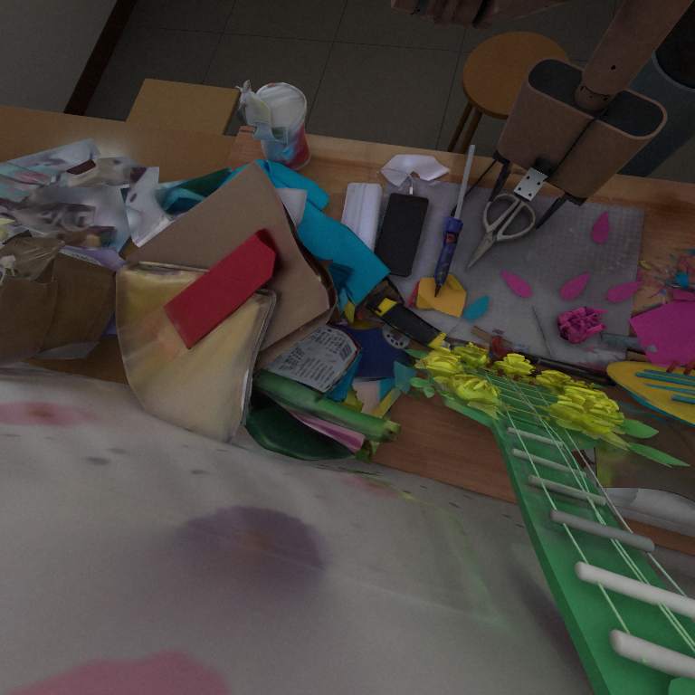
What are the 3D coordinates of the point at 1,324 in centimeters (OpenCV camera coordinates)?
(-47.2, -3.1, 41.5)

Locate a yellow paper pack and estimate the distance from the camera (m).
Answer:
[224, 357], 0.431 m

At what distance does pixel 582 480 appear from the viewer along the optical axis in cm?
22.6

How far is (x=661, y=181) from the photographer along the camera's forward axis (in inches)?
21.20

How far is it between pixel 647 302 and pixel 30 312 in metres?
0.947

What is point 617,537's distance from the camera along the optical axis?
164 millimetres

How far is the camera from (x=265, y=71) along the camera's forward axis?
164.8 cm

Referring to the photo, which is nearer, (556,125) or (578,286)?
(556,125)

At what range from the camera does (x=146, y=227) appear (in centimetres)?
60.4

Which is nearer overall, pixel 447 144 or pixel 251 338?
pixel 251 338

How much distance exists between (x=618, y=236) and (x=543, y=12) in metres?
1.842

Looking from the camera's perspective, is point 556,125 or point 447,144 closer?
point 556,125

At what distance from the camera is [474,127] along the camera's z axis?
105.2cm

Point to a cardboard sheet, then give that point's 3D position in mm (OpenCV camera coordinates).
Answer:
[320, 320], at (-36, -36, 408)

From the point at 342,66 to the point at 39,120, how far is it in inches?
56.56

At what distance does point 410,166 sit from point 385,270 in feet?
0.753

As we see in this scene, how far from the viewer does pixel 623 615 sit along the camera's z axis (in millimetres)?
132

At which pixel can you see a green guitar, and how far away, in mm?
[580, 543], 170 mm

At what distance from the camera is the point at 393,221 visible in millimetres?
572

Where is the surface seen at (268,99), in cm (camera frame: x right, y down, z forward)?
(-13.8, -43.3, 53.3)

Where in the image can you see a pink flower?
[579,327]
